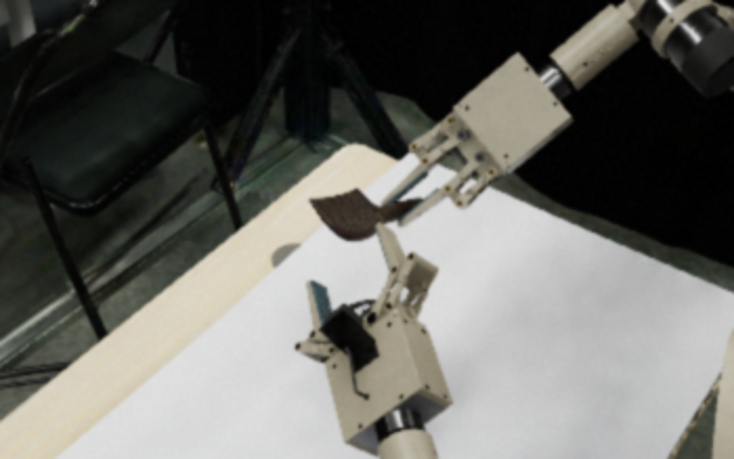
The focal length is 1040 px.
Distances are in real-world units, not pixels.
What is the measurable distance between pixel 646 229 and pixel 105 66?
3.702ft

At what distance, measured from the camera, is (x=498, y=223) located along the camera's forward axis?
1323 mm

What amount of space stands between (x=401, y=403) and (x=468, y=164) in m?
0.325

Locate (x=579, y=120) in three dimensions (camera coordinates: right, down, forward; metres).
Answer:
(0.426, -0.216, 2.112)

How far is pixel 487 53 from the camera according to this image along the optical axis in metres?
2.237

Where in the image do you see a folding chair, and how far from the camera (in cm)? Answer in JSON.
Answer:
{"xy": [51, 118], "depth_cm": 185.1}

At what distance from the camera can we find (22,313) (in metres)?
2.058

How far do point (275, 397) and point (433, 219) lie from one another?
0.348 meters

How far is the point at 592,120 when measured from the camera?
2.091 meters

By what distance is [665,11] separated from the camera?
0.964 meters

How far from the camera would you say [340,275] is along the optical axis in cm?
124.4

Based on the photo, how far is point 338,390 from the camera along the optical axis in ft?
2.704

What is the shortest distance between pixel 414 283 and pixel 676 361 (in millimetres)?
432

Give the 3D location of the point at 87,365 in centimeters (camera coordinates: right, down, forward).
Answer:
(-31.5, 15.4, 115.8)

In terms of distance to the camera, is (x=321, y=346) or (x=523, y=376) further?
(x=523, y=376)

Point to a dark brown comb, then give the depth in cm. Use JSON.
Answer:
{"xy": [347, 212], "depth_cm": 96.4}

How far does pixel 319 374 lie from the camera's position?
112.6 cm
